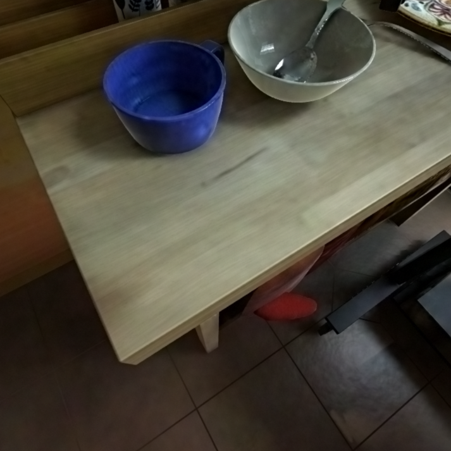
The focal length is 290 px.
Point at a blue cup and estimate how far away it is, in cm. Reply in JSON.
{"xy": [165, 92], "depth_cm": 31.9}
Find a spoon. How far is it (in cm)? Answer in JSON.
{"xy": [288, 67], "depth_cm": 31.8}
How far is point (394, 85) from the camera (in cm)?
33.7
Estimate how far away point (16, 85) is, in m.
0.28
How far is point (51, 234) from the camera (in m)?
1.25
